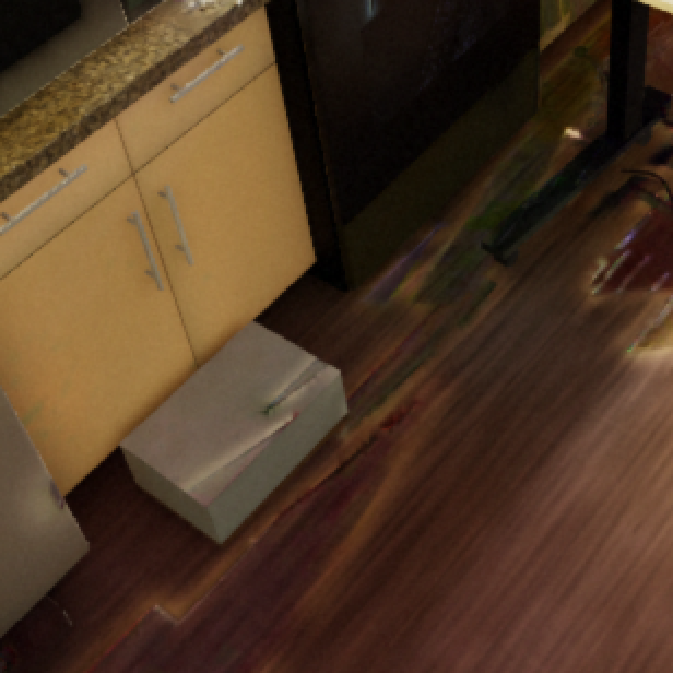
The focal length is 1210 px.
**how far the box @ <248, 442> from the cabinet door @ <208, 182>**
approx. 0.50 metres

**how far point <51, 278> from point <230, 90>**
approx. 0.48 metres

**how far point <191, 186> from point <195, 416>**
approx. 0.46 metres

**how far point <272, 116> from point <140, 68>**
approx. 0.41 metres

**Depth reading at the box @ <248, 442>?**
approx. 2.34 metres

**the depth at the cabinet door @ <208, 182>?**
approx. 2.30 metres

